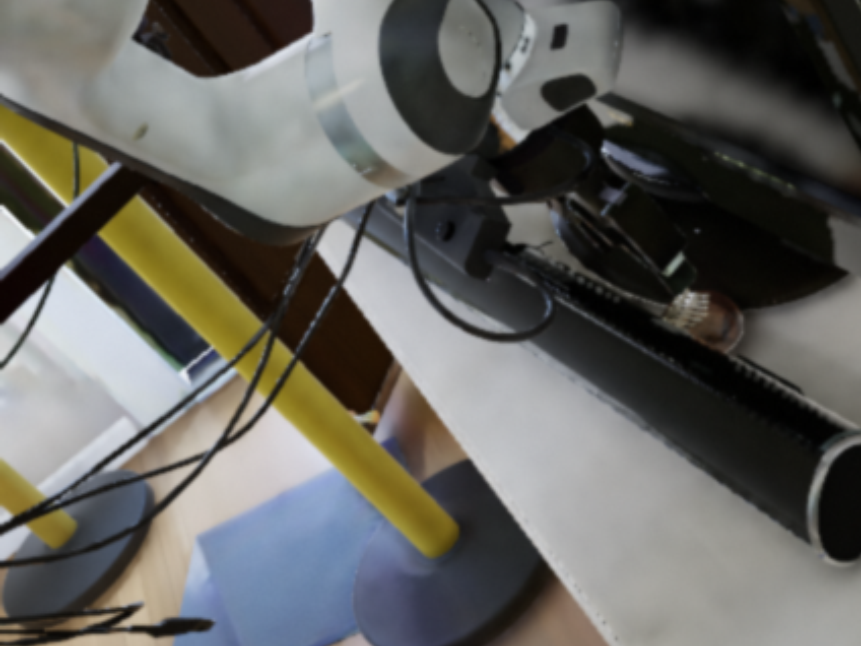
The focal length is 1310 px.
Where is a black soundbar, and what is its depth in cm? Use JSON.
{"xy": [839, 500], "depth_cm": 74.3}
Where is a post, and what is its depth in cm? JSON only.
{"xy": [447, 594], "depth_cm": 184.0}
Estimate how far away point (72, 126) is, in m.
0.627
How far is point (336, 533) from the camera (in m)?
2.158
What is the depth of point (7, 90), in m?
0.575
